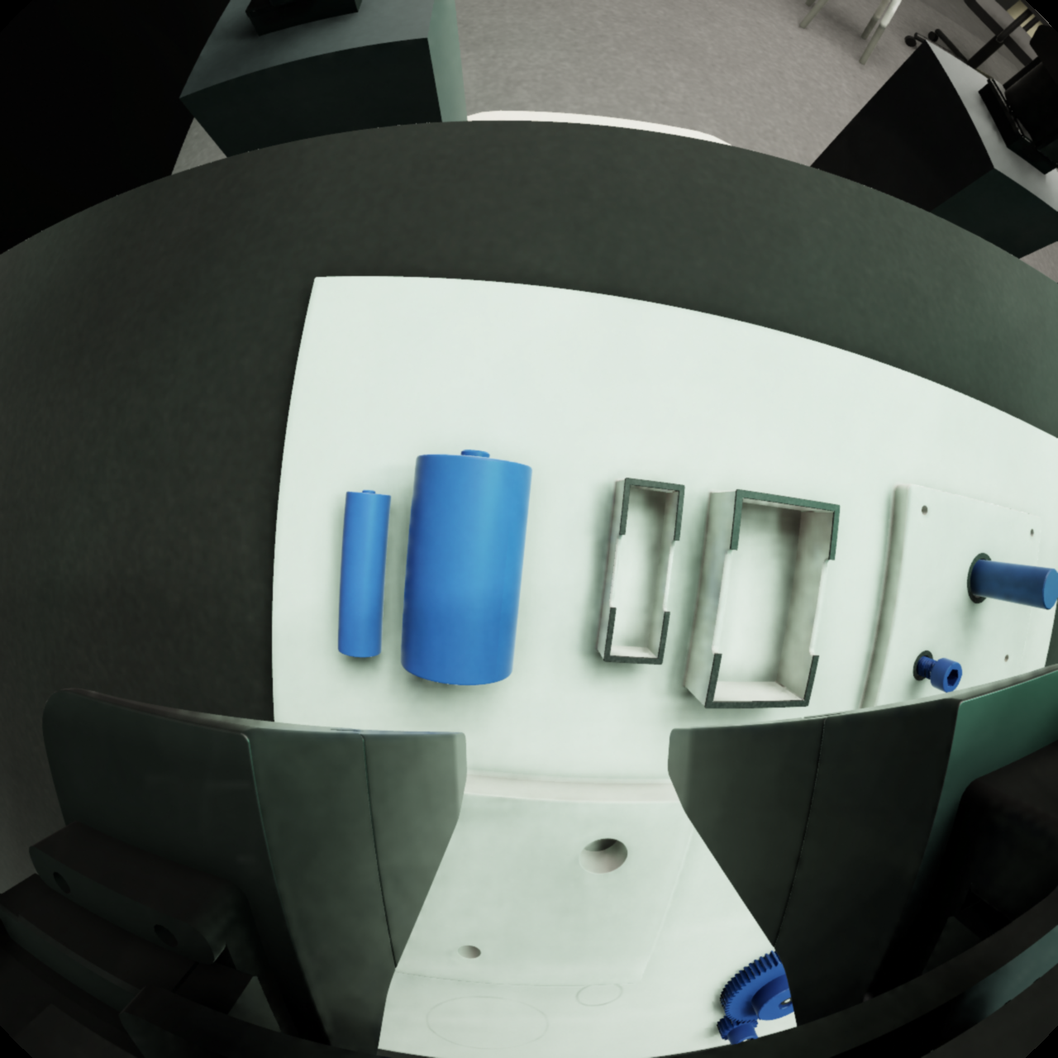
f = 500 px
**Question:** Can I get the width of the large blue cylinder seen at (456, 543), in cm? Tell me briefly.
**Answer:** Best guess: 3.1 cm.

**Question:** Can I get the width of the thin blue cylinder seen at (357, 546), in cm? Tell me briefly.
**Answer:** Best guess: 1.4 cm.

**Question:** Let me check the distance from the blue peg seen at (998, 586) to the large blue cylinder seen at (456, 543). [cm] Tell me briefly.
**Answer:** roughly 20.7 cm

